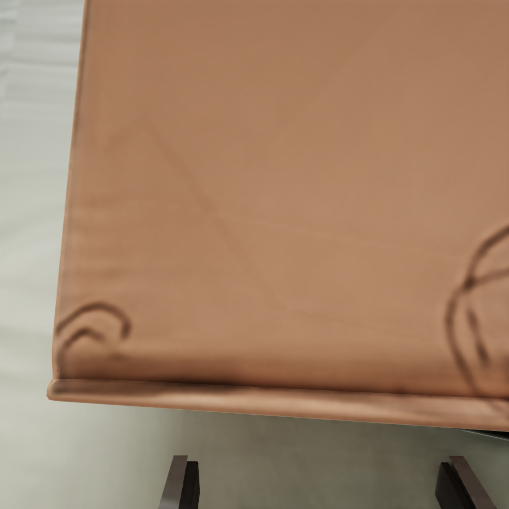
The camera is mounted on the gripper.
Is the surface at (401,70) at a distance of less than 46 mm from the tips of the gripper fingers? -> nope
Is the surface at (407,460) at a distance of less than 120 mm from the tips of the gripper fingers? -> yep
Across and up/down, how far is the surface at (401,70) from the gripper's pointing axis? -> right 17 mm / up 108 mm
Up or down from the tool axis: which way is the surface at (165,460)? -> down
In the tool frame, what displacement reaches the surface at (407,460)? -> right 45 mm / down 39 mm / forward 42 mm
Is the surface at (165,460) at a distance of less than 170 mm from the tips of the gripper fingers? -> yep
